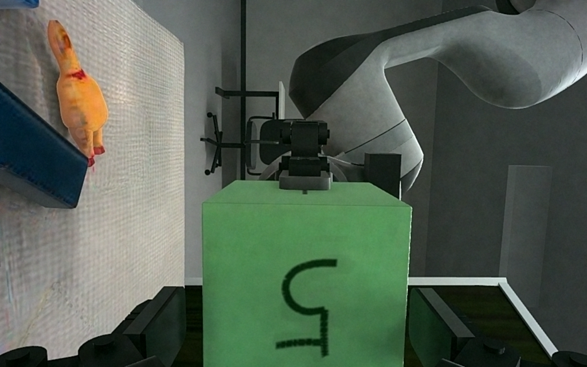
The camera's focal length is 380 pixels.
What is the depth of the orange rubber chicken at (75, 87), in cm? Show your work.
Real size ≈ 15.1 cm
Opposite edges: (53, 19), (98, 154)
Size in the image = √((98 − 53)² + (154 − 19)²) = 142 px
Distance from the camera = focal length × real size / size in the image = 380 × 15.1 / 142 = 40.4 cm
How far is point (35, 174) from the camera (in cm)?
32.1
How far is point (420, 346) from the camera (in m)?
0.130
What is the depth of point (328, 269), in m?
0.125
